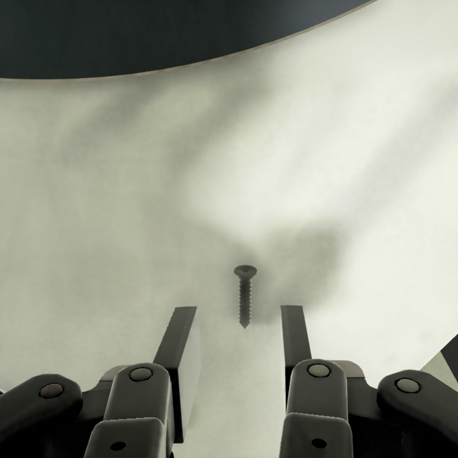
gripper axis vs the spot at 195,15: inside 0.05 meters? nope
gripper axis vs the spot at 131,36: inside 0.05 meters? nope
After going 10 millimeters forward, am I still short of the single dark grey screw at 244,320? yep
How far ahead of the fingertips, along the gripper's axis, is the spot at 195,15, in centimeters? 0.5 centimeters
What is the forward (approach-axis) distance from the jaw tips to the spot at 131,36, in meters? 0.006 meters
